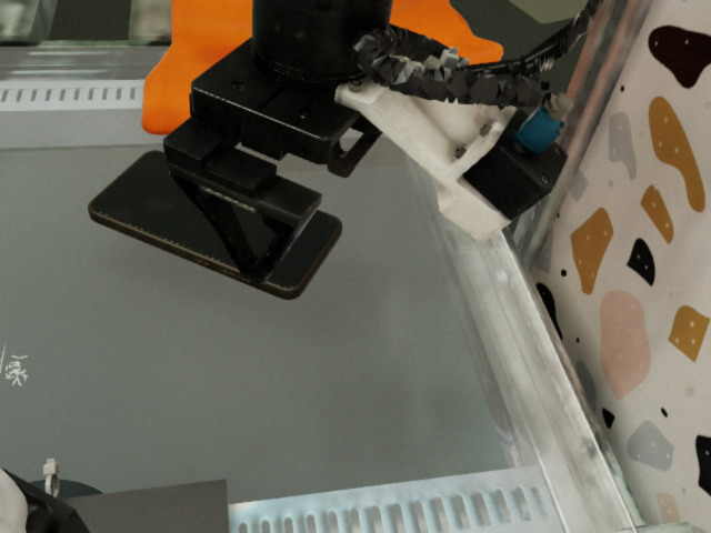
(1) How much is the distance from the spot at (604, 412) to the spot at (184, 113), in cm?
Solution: Roughly 37.2 centimetres in a straight line.
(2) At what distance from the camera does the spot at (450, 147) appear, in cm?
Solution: 28.6 centimetres.
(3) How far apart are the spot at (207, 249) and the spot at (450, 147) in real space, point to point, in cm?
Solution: Just about 19.9 centimetres.
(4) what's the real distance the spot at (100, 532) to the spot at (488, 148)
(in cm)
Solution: That's roughly 24.4 centimetres.
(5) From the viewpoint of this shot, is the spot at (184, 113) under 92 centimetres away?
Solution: yes
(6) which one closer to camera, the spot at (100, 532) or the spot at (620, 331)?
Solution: It's the spot at (100, 532).
